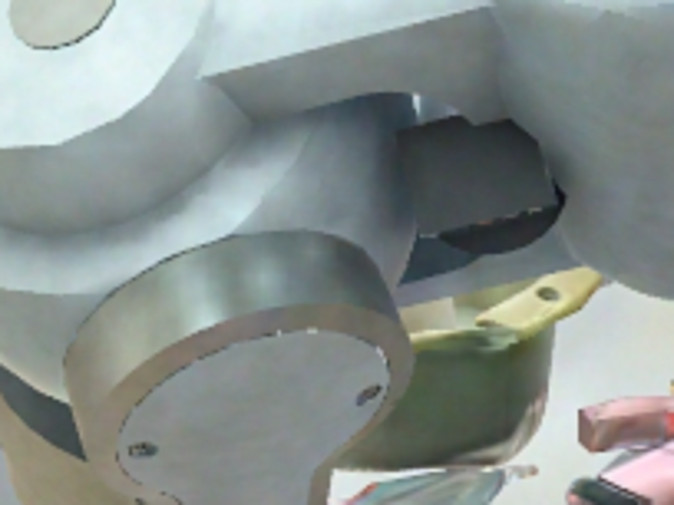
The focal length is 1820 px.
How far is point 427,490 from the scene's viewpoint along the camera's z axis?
0.686m

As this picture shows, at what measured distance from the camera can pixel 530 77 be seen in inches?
11.08

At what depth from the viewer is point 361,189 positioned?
0.993ft

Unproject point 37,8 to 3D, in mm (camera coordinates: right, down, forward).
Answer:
(-48, -39, 292)

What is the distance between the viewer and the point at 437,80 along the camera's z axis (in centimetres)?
28.8

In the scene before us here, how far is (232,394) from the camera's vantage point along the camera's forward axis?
0.947ft

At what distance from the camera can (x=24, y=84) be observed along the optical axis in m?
0.286

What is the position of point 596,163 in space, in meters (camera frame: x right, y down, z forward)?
(0.041, -0.014, 0.293)

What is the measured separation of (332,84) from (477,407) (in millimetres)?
423

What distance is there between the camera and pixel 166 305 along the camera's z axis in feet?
0.926

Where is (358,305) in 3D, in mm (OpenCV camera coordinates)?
(3, 8, 288)

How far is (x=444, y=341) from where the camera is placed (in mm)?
676

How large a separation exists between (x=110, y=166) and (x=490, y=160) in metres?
0.062

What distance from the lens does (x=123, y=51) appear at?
28.4cm
